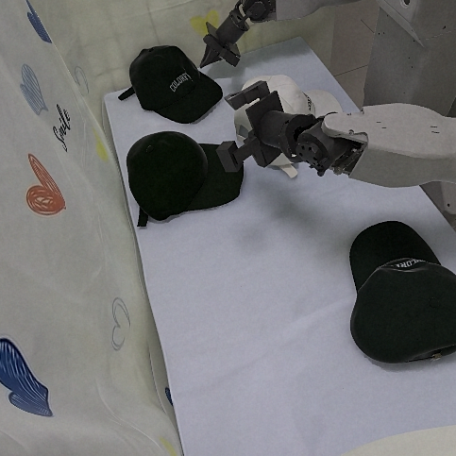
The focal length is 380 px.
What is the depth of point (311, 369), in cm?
63.8
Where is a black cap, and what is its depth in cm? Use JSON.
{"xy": [411, 290], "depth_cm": 58.4}
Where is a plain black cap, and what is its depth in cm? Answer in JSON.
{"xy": [167, 185], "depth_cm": 76.8}
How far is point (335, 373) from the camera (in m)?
0.632
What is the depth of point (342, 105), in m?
0.984
